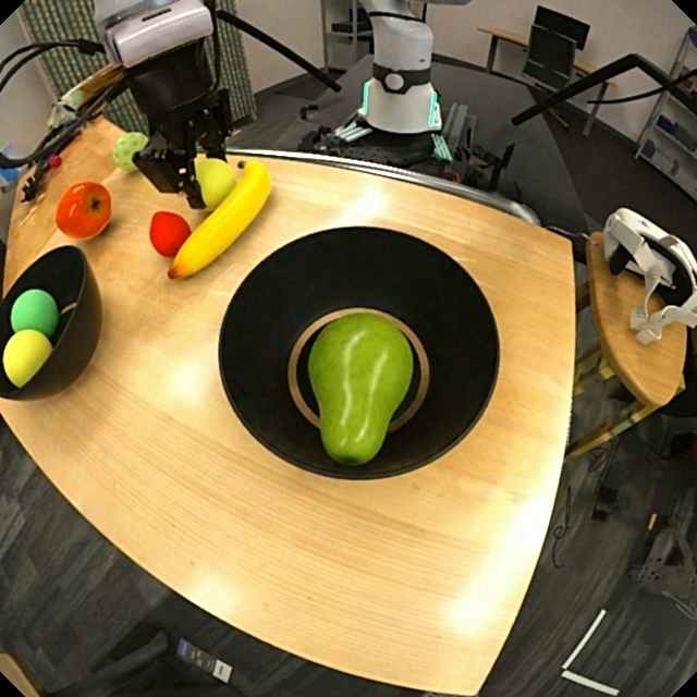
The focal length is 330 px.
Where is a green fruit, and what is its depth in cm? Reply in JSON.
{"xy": [367, 376], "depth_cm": 16.8}
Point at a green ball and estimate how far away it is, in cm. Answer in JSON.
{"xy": [31, 310], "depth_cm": 22.0}
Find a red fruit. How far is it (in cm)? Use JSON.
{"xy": [78, 202], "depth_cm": 27.0}
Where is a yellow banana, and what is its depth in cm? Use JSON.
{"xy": [198, 252], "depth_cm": 27.0}
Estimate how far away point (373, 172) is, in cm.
39.4
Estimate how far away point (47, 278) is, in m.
0.26
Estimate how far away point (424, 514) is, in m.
0.20
